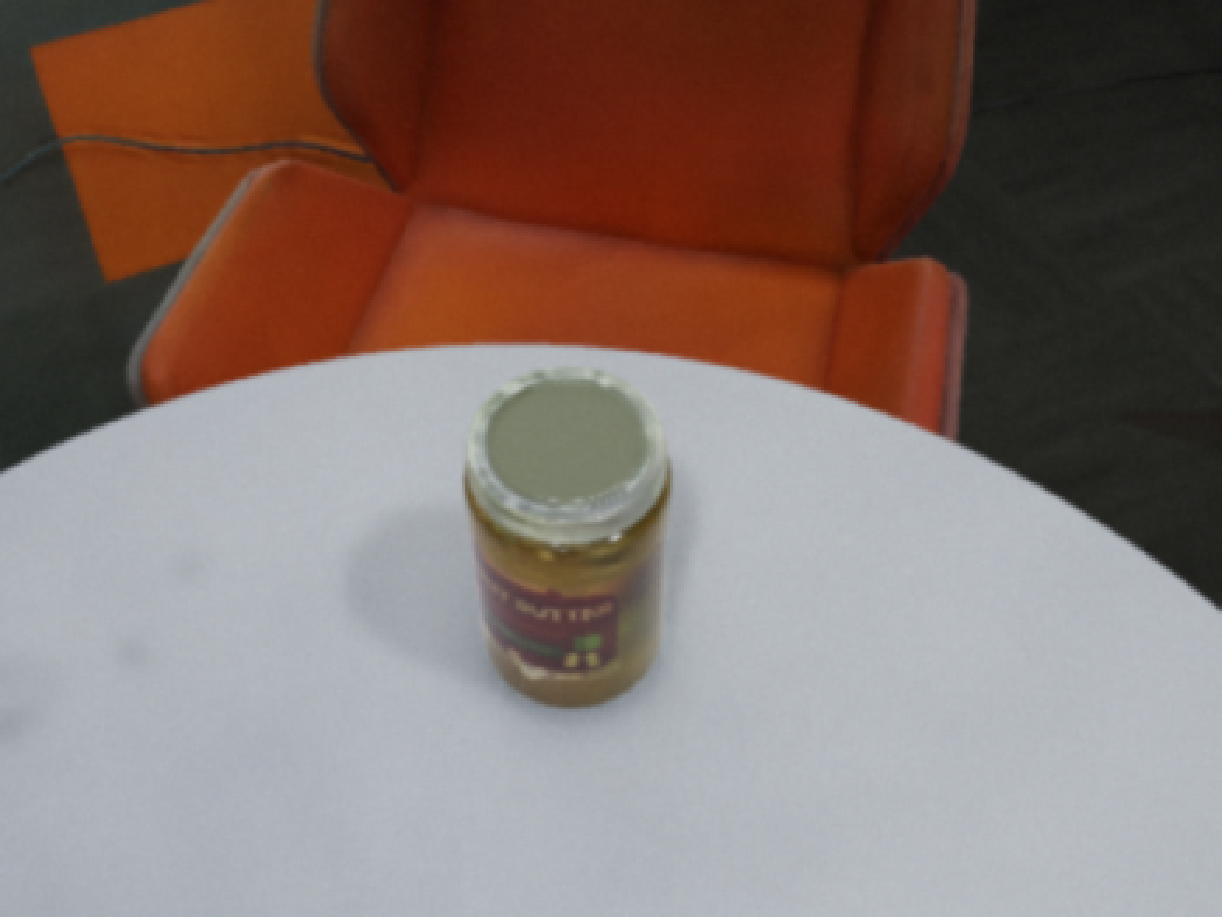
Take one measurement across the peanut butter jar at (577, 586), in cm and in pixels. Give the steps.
Real size ≈ 8.5 cm
Endpoints: (476, 593), (666, 580)
Size in pixels = √((666 - 476)² + (593 - 580)²) = 190 px
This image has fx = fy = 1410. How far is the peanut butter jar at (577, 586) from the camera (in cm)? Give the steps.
Distance from the camera = focal length · real size / size in pixels = 1410 · 8.5 / 190 = 63.1 cm
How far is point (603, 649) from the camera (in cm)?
62.9
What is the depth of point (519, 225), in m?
1.347
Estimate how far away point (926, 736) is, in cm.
65.4
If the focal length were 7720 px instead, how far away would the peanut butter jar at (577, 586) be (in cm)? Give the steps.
Distance from the camera = focal length · real size / size in pixels = 7720 · 8.5 / 190 = 345.4 cm
